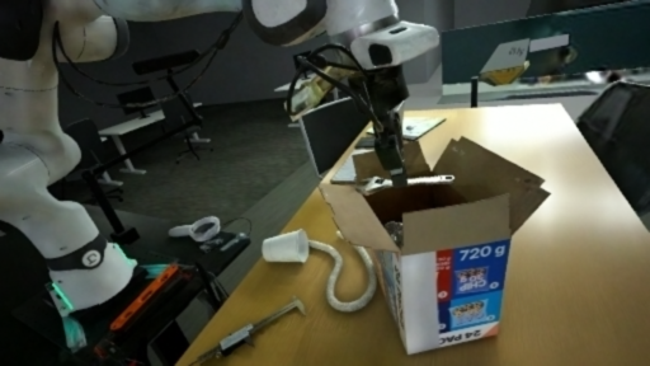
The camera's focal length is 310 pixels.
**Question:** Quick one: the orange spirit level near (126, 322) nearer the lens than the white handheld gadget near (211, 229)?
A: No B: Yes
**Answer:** B

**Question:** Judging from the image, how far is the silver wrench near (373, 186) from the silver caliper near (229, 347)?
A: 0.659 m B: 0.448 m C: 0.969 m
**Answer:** B

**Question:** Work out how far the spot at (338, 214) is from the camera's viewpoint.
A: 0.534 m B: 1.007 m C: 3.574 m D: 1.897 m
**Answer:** A

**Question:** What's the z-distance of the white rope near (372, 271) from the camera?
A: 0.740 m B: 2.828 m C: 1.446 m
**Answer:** A

